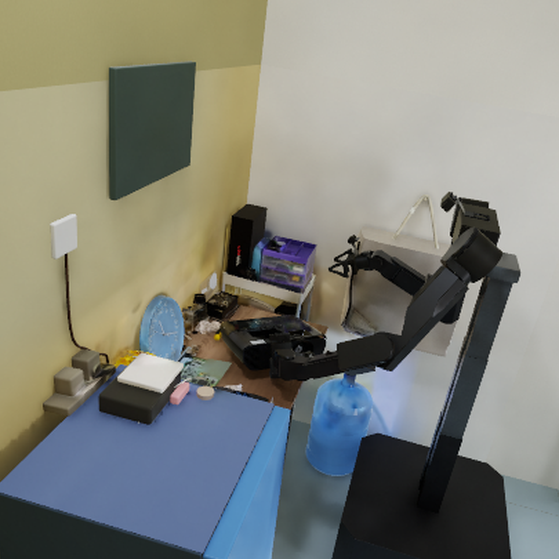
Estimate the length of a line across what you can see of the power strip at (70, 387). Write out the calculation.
Actual span: about 16.9 cm
Edges: (46, 411), (99, 359)
Apparent span = sqrt((99 - 46)^2 + (411 - 359)^2) = 74 px
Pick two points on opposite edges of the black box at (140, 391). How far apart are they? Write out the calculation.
Actual span: about 14.4 cm
Edges: (110, 383), (169, 399)
Apparent span = sqrt((169 - 110)^2 + (399 - 383)^2) = 61 px
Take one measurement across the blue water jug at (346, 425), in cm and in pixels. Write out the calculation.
Actual span: about 25.3 cm
Edges: (312, 419), (368, 430)
Apparent span = sqrt((368 - 312)^2 + (430 - 419)^2) = 57 px
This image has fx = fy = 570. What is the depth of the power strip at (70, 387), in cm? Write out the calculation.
Depth = focal length * actual span / apparent span = 570 * 16.9 / 74 = 130.2 cm
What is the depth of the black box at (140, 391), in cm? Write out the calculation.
Depth = focal length * actual span / apparent span = 570 * 14.4 / 61 = 134.6 cm
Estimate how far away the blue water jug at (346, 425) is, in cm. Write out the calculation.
Depth = focal length * actual span / apparent span = 570 * 25.3 / 57 = 253.0 cm
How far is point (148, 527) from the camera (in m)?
1.069
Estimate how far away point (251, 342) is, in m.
1.836
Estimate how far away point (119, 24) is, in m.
1.262
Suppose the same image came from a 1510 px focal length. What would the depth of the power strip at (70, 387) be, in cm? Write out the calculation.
Depth = focal length * actual span / apparent span = 1510 * 16.9 / 74 = 344.9 cm
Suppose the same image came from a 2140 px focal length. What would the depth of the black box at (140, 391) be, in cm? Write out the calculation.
Depth = focal length * actual span / apparent span = 2140 * 14.4 / 61 = 505.2 cm
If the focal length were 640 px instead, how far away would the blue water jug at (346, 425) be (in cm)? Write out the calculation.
Depth = focal length * actual span / apparent span = 640 * 25.3 / 57 = 284.1 cm
